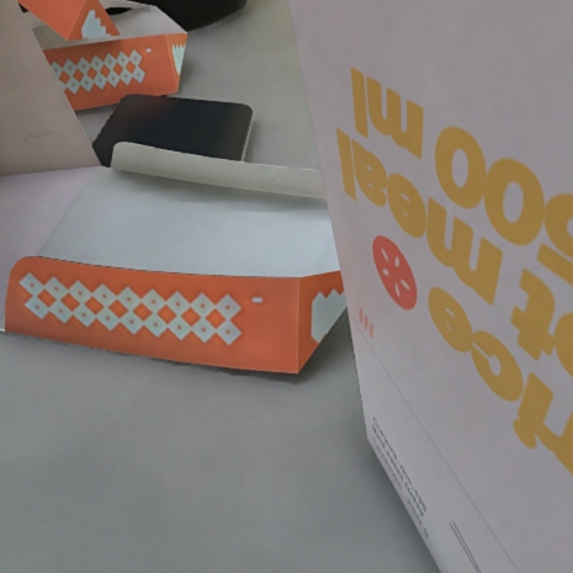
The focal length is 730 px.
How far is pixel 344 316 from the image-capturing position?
27.9cm

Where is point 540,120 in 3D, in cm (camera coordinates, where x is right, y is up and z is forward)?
(3.3, 2.2, 9.6)

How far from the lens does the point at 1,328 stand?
25.5cm

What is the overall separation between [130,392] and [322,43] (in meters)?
0.14

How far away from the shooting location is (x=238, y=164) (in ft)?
0.98

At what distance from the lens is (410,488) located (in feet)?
0.64

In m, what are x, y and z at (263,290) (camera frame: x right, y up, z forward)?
(-0.008, -0.001, 0.234)

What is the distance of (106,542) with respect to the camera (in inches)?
7.55

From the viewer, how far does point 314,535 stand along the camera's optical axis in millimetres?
198

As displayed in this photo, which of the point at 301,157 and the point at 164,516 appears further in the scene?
the point at 301,157

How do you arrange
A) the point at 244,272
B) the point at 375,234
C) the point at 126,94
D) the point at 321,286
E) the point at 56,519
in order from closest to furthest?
the point at 375,234 < the point at 56,519 < the point at 321,286 < the point at 244,272 < the point at 126,94

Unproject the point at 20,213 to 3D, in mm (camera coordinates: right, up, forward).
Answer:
(-110, 30, 304)

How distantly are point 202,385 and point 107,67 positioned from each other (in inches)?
9.51

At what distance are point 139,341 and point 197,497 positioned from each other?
6.3cm

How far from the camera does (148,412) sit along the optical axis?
0.23m

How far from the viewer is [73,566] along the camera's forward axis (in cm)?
18.5

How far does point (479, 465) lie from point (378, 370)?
4.8cm

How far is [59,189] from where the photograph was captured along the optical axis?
31.7cm

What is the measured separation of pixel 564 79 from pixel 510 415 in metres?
0.06

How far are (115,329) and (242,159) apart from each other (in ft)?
0.48

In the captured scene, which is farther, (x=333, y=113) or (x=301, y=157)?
(x=301, y=157)

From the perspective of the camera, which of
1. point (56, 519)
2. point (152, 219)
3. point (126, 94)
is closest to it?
point (56, 519)

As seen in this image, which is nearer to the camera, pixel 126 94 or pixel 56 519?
pixel 56 519
